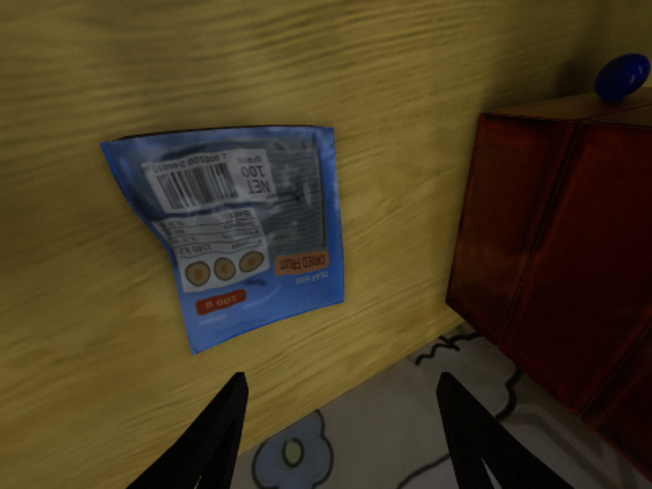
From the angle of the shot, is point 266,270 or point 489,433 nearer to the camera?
point 489,433

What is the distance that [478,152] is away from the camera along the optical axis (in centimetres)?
22.5

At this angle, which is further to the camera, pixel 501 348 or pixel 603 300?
pixel 501 348

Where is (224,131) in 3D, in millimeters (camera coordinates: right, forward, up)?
(-59, 153, 65)

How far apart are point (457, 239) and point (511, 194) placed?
76 millimetres

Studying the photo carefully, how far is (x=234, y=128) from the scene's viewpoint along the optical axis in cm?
15.4

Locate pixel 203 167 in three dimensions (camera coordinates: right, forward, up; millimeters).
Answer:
(-71, 153, 44)

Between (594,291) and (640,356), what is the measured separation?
4.3 centimetres

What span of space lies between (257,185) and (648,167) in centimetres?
21.3

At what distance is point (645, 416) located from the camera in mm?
167

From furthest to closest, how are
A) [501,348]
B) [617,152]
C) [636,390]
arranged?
1. [501,348]
2. [636,390]
3. [617,152]

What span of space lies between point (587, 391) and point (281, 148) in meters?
0.281

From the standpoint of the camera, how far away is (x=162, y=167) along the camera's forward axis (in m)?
0.148

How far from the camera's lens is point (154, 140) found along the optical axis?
5.60 inches

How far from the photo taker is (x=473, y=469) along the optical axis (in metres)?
0.089

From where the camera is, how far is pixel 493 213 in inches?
9.00

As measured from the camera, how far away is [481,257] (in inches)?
10.01
